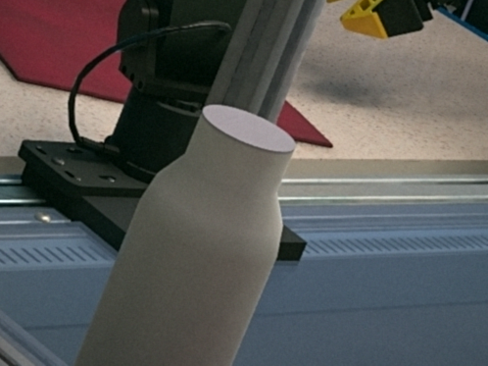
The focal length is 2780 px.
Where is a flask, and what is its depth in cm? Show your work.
Position in the image: (180, 298)
Edge pixels: (129, 226), (266, 281)
Size in the image = √((266 - 129)² + (281 - 226)²) = 148 px
Actual size ≈ 7.1 cm
Distance = focal length × actual size / size in the image = 2780 × 7.1 / 148 = 133.4 cm
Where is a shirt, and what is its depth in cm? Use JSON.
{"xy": [36, 25], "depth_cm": 235.6}
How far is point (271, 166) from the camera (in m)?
1.319
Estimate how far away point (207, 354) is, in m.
1.334
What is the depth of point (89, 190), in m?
1.969
